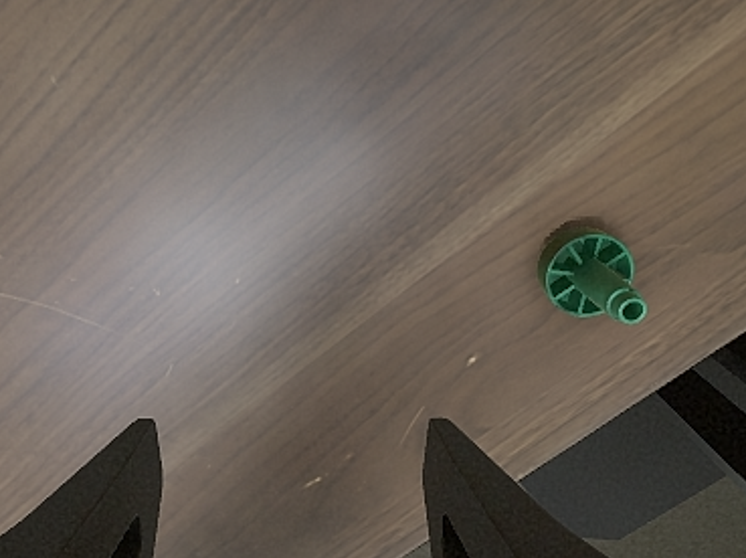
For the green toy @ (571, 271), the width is 4 cm.
